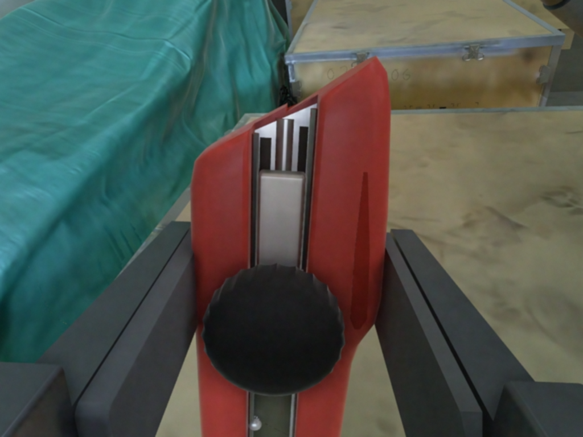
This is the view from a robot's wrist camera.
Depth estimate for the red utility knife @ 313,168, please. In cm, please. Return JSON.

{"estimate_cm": 5.9}

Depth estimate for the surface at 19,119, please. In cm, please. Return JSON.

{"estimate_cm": 53.5}

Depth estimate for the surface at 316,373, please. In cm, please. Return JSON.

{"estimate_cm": 6.1}

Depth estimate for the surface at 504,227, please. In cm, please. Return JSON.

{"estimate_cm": 42.4}

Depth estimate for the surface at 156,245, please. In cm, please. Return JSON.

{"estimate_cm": 6.6}

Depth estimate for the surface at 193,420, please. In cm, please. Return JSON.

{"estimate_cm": 29.7}

